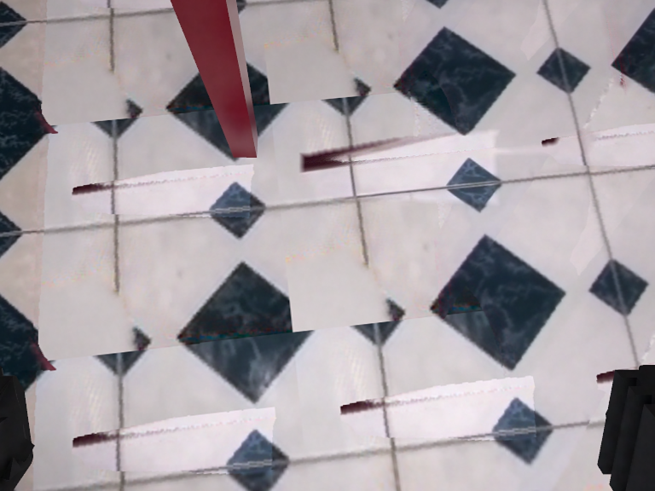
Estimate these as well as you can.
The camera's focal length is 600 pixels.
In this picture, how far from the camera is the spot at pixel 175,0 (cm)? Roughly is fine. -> about 49 centimeters
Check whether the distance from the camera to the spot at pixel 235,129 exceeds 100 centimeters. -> no
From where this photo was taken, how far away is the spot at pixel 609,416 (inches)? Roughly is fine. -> about 3 inches
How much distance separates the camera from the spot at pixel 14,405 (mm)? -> about 81 millimeters
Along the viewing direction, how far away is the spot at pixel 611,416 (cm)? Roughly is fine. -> about 8 centimeters
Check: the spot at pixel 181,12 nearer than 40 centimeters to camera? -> no
